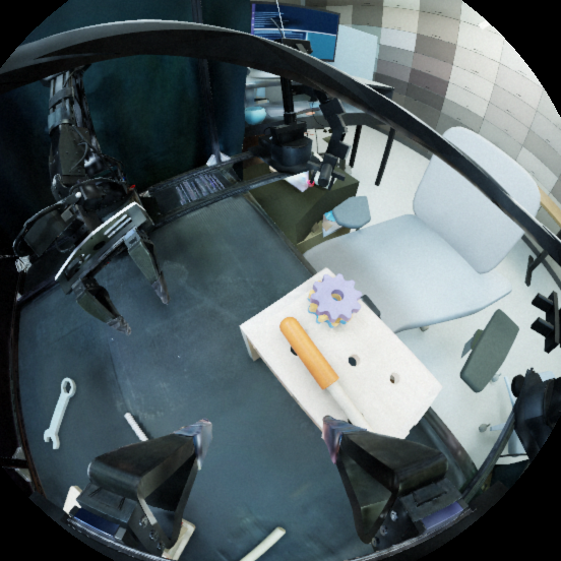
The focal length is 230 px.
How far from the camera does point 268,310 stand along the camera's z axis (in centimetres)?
24.4

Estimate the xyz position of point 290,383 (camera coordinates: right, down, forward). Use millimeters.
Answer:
(10, 98, 202)

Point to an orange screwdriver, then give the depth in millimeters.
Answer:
[317, 360], 196 millimeters

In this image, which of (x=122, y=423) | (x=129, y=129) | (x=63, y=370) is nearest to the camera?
(x=122, y=423)

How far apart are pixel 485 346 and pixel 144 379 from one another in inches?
28.26

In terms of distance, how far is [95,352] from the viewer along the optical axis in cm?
31.3

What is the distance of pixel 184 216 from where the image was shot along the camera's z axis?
50.8 centimetres

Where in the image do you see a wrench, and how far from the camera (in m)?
(62, 399), 0.240 m

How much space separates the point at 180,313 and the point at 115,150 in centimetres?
52.1

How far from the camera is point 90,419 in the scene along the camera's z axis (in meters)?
0.244

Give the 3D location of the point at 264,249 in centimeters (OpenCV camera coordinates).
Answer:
(-3.2, -6.3, 45.6)

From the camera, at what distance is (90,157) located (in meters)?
0.303

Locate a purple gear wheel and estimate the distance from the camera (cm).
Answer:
(340, 312), 21.4 cm

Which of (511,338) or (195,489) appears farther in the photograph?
(511,338)

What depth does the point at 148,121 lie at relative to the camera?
0.426 metres

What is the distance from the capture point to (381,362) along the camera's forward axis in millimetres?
213

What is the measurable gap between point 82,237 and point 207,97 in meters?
0.512

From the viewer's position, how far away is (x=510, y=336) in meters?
0.385

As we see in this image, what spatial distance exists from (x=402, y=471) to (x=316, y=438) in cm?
28.2

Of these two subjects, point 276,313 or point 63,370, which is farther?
point 63,370
